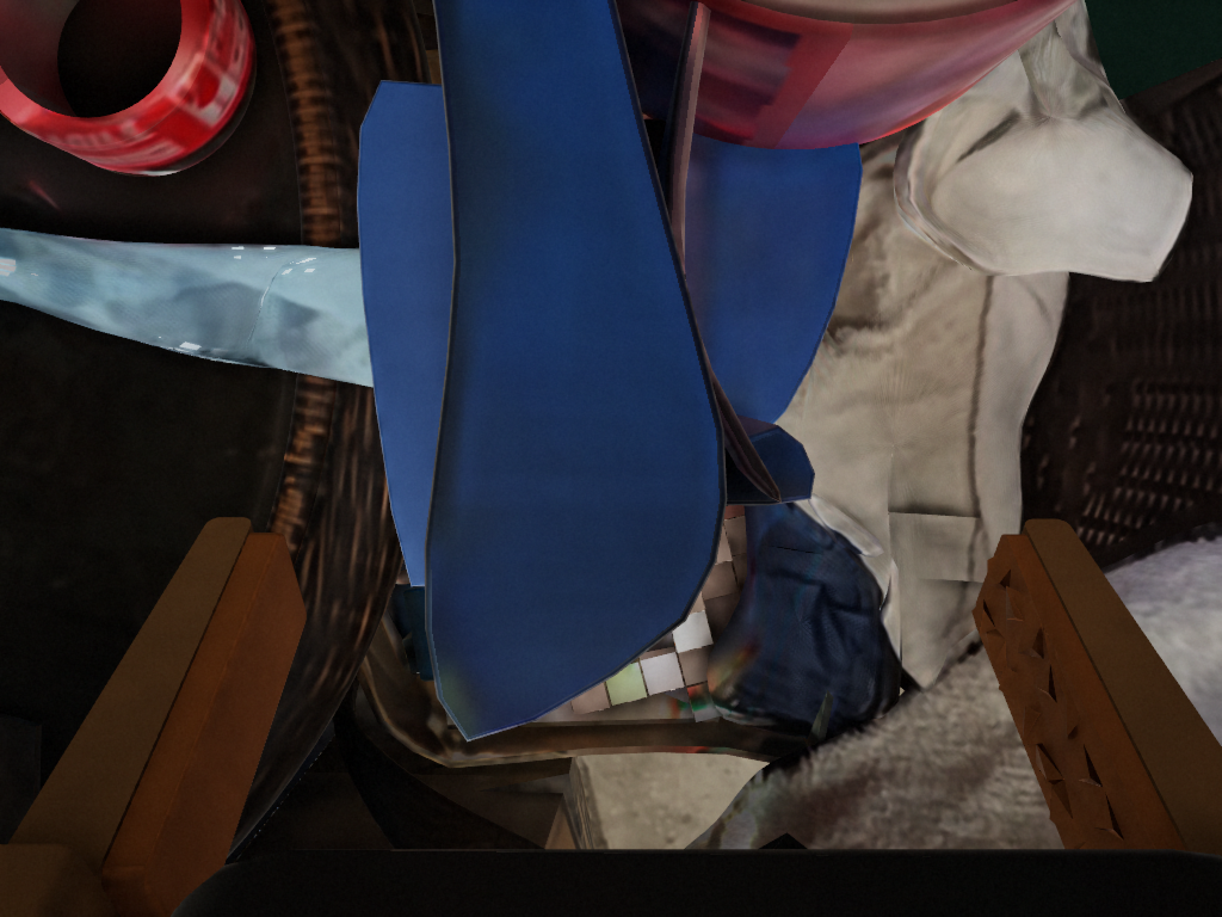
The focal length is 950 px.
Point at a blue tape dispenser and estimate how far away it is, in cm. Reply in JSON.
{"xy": [553, 494], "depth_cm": 9.2}
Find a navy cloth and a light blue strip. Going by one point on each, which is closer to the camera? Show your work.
Navy cloth: pixel (796, 582), depth ≈ 54.7 cm
Light blue strip: pixel (214, 317), depth ≈ 41.0 cm
Comparison: 41.0 < 54.7
Closer: light blue strip
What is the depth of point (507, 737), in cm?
58.6
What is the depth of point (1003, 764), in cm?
48.5
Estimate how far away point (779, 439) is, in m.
0.109
